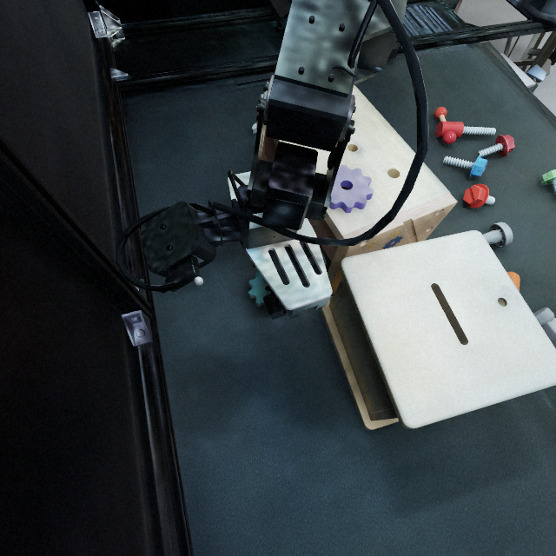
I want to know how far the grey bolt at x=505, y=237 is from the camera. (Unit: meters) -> 0.421 meters
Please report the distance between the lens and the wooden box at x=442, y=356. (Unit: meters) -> 0.261 meters
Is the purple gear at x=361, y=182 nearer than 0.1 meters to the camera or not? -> no
